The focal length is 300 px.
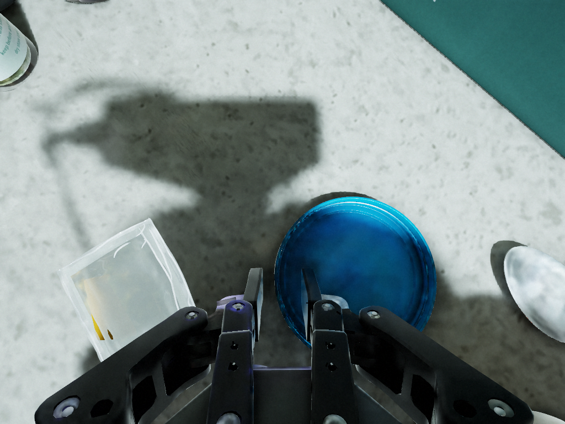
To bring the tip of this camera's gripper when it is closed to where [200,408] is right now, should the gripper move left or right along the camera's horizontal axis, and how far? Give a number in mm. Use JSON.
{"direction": "left", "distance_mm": 23}

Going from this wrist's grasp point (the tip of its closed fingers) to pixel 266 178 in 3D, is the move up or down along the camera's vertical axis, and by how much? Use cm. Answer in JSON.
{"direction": "up", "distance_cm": 6.4}

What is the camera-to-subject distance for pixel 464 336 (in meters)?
0.183

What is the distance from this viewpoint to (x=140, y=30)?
0.219 meters

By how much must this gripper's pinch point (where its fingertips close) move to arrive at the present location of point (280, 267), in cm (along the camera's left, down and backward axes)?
(0.2, -0.7, -1.2)

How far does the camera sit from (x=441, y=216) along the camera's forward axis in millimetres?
196

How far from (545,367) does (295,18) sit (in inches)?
11.09

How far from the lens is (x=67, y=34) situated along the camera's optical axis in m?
0.217

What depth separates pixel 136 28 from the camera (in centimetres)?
21.9

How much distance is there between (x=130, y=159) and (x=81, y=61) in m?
0.083

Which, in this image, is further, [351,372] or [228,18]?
[228,18]

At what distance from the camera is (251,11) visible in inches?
8.76

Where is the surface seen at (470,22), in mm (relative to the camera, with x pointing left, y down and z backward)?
(-117, -117, -187)

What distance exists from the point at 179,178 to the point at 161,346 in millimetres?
120

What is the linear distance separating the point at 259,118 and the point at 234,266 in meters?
0.101

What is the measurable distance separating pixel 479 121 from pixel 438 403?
195 mm

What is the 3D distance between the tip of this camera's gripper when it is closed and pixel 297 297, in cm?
1.7

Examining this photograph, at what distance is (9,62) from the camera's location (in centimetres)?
19.1

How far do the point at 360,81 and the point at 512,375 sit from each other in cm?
20.9

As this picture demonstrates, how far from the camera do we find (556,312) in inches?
7.23

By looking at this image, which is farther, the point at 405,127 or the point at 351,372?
the point at 405,127

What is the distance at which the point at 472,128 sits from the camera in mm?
208

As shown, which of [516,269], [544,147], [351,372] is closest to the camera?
[351,372]

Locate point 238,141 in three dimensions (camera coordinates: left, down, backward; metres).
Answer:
(0.030, -0.048, -0.204)

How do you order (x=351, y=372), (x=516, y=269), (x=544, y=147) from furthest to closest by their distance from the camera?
(x=544, y=147) → (x=516, y=269) → (x=351, y=372)

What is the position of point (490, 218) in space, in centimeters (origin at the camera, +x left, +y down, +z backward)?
(-13.6, 0.4, -19.7)
